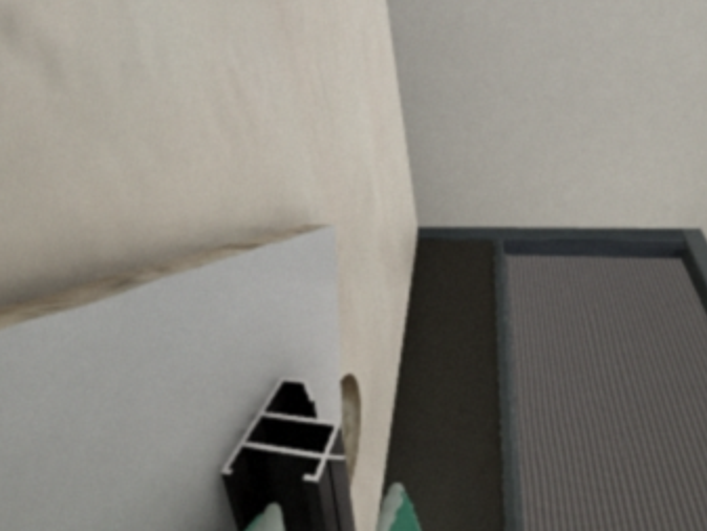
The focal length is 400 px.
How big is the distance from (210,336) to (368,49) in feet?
0.854

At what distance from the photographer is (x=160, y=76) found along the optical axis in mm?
100

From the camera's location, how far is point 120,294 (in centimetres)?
7.6

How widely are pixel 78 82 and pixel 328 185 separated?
0.469ft

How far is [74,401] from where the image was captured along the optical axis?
0.070 m

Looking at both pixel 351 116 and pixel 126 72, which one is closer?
pixel 126 72

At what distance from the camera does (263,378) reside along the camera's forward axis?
128 mm

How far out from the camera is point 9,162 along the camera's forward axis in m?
0.071

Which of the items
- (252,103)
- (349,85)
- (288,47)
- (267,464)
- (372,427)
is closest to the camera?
(267,464)

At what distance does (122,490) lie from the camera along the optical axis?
3.18 inches

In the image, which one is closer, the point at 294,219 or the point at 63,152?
the point at 63,152

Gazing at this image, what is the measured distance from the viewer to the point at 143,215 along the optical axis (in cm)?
9.9

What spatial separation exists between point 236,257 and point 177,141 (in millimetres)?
35

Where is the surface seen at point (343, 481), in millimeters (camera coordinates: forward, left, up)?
(121, 3, -60)

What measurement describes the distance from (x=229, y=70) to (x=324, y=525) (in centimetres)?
13.5

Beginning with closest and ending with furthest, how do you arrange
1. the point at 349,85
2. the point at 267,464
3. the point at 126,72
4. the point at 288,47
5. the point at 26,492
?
the point at 26,492, the point at 126,72, the point at 267,464, the point at 288,47, the point at 349,85

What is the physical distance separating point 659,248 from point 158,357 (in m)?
0.547

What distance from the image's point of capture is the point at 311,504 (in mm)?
106

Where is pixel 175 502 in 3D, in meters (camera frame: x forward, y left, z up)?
(0.095, 0.038, -0.050)

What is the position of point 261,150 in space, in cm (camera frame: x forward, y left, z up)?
(14.8, 3.5, 4.5)

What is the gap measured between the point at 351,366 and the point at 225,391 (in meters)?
0.167

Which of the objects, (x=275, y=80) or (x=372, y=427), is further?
(x=372, y=427)

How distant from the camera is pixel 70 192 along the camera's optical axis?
81mm
